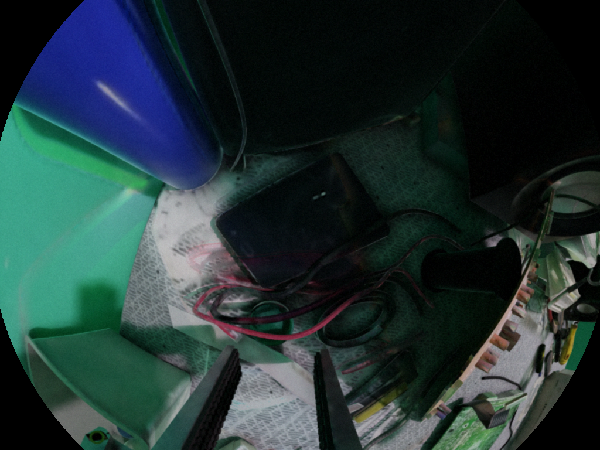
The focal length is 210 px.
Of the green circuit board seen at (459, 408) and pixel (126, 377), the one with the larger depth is the green circuit board seen at (459, 408).
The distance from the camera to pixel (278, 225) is 140mm.
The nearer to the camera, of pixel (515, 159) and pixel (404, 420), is pixel (515, 159).
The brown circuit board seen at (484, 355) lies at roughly 76mm from the camera.
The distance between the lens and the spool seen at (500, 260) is 82mm.
